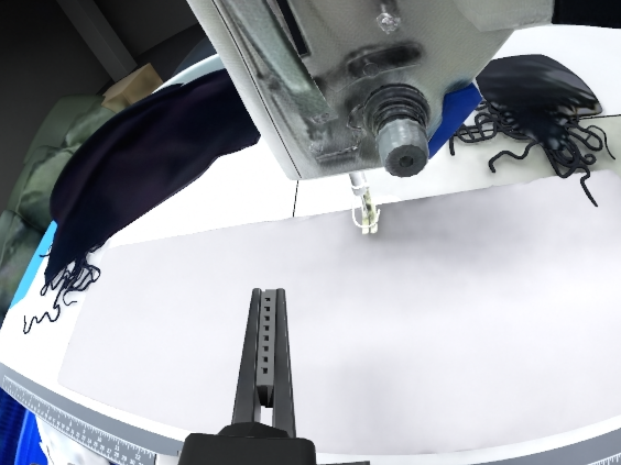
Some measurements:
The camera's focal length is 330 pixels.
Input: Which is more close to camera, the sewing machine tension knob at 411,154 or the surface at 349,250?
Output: The sewing machine tension knob at 411,154.
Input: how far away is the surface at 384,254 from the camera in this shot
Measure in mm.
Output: 215 millimeters.
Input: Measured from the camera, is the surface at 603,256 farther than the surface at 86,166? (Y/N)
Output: N.
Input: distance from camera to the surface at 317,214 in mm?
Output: 260 millimeters.
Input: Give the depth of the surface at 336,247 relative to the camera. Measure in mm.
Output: 232 millimeters.
